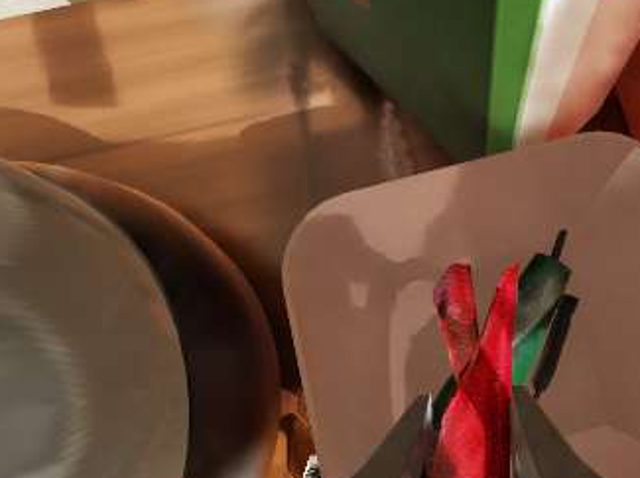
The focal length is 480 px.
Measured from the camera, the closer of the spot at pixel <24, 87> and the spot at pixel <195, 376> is the spot at pixel <195, 376>.
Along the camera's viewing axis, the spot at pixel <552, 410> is 14 cm out.
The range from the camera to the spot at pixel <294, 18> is 21 cm.
